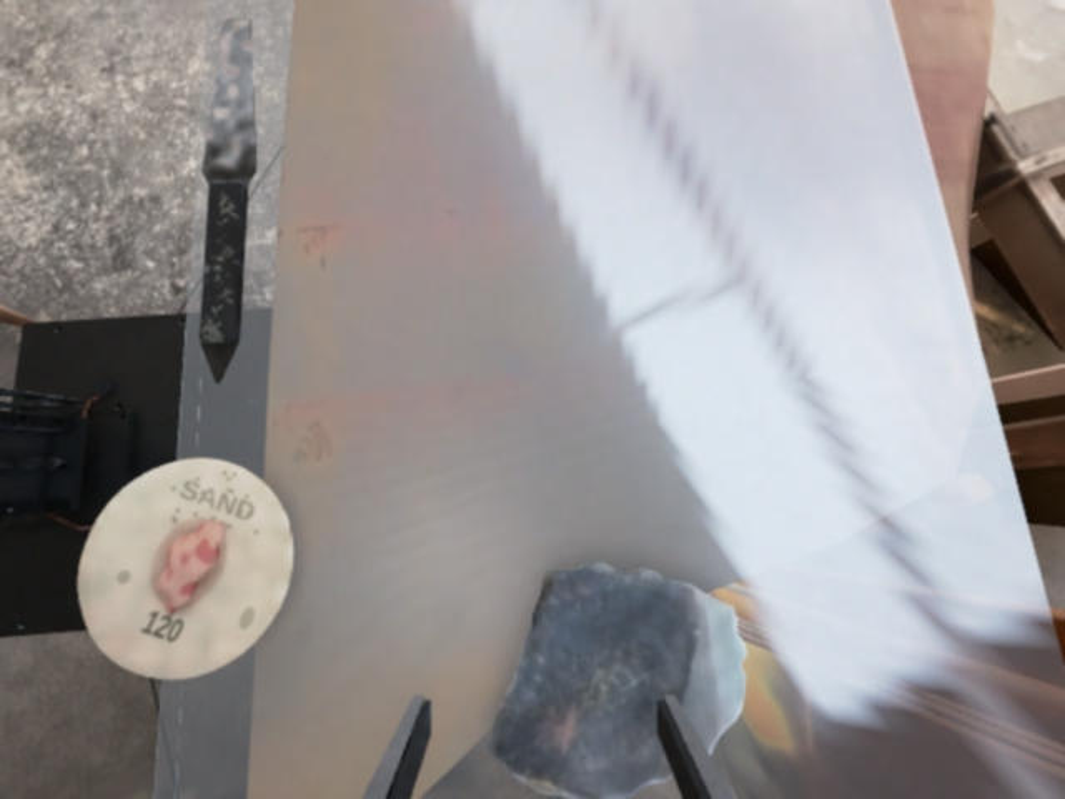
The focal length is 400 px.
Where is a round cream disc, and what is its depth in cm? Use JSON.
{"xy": [167, 643], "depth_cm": 17.4}
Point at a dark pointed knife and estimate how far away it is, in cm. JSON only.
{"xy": [222, 165], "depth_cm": 21.1}
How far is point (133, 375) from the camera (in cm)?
67.7
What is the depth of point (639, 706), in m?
0.17
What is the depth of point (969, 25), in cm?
24.6
